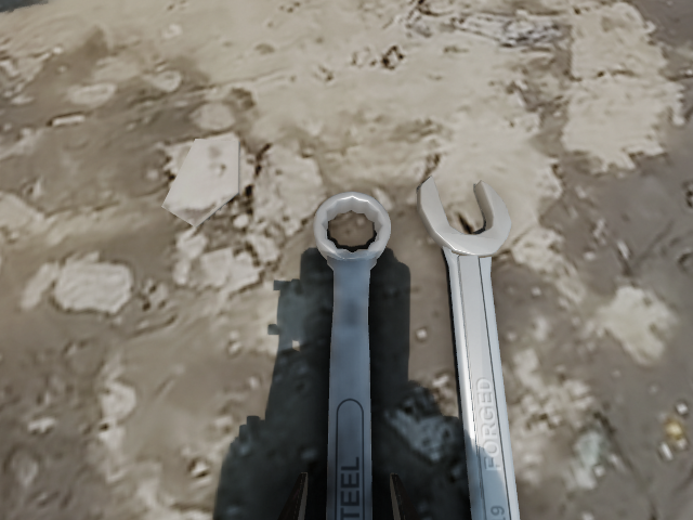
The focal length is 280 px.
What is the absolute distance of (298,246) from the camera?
4.99 inches

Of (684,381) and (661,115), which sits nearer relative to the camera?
(684,381)

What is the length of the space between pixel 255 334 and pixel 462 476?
96mm

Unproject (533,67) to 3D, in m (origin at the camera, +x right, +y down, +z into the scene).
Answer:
(0.100, -0.102, 0.150)

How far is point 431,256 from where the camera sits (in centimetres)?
12.5

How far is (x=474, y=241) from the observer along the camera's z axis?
11.9 centimetres

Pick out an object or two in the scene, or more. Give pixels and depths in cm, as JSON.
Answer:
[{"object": "silver ring wrench", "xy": [349, 379], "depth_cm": 10.6}, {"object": "silver open end wrench", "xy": [471, 341], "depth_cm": 11.0}]

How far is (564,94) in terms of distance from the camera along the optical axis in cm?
14.6

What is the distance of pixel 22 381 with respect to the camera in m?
0.114

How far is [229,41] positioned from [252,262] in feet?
0.417

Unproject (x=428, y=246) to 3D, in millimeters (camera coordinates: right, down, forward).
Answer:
(37, -6, 127)

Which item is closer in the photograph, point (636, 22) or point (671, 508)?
point (671, 508)

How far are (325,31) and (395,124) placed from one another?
70mm

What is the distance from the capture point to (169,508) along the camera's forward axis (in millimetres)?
103

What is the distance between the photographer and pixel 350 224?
0.424 feet

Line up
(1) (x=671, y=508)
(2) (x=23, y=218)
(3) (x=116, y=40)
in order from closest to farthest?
(1) (x=671, y=508) < (2) (x=23, y=218) < (3) (x=116, y=40)

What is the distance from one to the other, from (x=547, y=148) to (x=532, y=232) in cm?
4.5

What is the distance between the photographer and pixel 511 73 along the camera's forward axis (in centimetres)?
14.9
